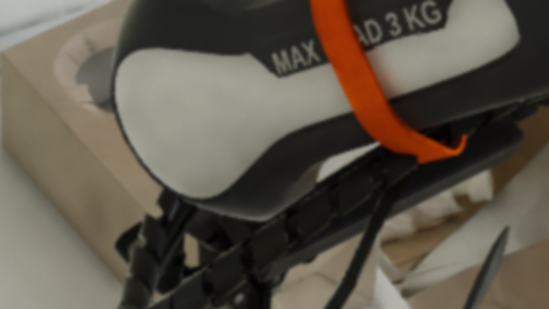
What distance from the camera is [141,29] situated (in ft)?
3.065

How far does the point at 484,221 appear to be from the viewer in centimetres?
169.2

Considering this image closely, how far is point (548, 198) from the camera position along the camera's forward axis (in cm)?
169.3

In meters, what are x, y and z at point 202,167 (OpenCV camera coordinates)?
(-0.027, 0.005, 0.933)

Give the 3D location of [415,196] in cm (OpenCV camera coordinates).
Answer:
(6.0, 1.8, 107.9)

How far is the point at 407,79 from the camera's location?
2.789 ft

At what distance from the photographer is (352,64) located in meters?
0.858

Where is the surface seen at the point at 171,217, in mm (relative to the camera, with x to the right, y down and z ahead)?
(-42, 26, 1046)

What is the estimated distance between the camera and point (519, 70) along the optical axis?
0.814 m

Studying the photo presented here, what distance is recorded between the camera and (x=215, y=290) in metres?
0.896

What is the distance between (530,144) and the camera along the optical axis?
1.844 m

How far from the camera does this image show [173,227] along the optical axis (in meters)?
1.043
